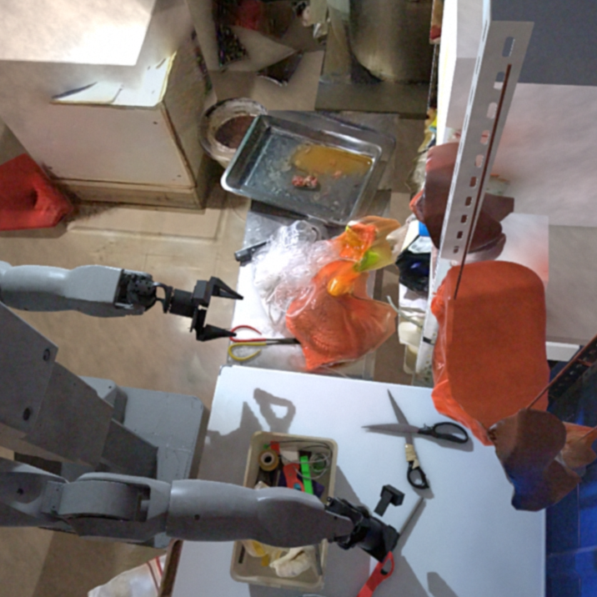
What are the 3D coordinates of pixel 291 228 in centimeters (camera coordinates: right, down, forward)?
(-1.8, -18.4, 165.0)

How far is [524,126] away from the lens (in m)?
1.057

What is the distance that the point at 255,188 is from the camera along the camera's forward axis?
1.842 meters

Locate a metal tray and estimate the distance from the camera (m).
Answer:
(257, 156), 1.889 m

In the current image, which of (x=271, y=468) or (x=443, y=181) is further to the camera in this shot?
(x=271, y=468)

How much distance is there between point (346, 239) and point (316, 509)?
2.406ft

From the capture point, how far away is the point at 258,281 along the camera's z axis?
1.641 meters

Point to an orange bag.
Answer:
(331, 325)

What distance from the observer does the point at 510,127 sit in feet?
3.492

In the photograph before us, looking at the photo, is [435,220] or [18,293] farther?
[18,293]

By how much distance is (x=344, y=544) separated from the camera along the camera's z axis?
1197 mm

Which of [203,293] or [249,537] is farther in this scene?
[203,293]

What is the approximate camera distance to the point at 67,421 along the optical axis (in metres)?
1.464

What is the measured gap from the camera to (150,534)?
109.0cm

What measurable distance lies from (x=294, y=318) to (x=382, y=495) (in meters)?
0.489

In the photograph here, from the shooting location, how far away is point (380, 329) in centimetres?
154.1

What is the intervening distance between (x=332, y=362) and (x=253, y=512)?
0.501 m

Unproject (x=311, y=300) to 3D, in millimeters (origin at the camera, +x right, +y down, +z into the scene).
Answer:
(31, 5, 1534)

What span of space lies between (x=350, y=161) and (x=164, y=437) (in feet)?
3.585
